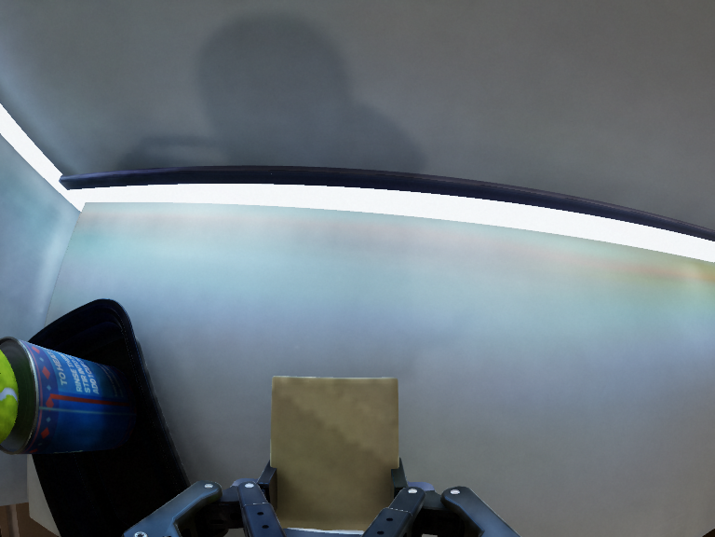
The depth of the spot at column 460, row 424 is 23.0 cm.
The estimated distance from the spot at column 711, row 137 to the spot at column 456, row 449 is 31.0 cm.
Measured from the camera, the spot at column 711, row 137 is 14.0 cm away.
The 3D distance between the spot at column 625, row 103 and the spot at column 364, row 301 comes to 23.6 cm.
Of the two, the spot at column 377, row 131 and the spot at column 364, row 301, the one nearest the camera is the spot at column 377, row 131.
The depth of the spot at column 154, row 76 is 16.0 cm.
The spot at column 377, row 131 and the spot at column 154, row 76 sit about 14.8 cm from each other.
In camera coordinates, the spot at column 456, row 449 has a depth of 22.3 cm.
